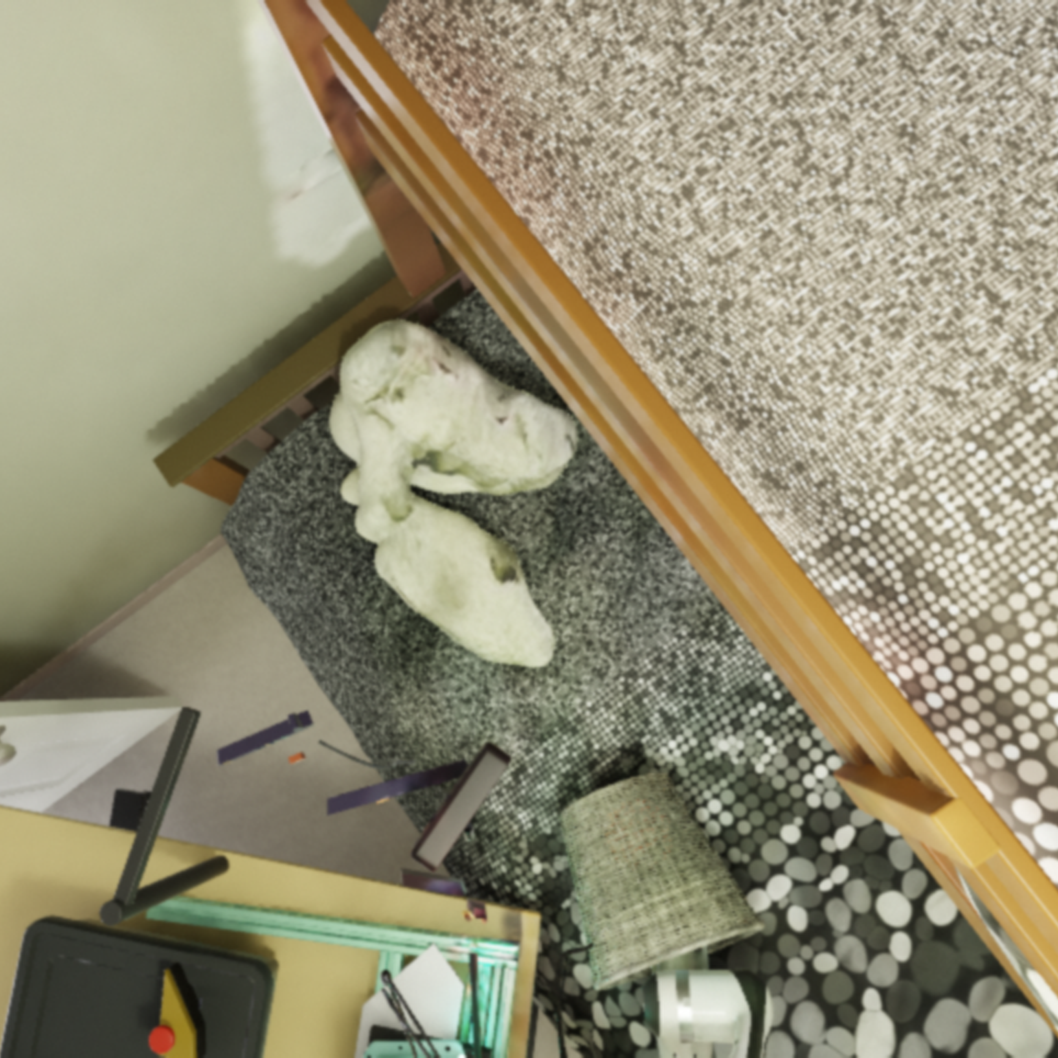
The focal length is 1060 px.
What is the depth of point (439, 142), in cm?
95.2
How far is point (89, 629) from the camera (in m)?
2.771
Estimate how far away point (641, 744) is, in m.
1.839
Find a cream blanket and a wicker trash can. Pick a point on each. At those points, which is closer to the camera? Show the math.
Cream blanket: at (425, 555), depth: about 187.3 cm
Wicker trash can: at (616, 972), depth: about 156.7 cm
Depths: 156.7 < 187.3
Closer to the camera: wicker trash can
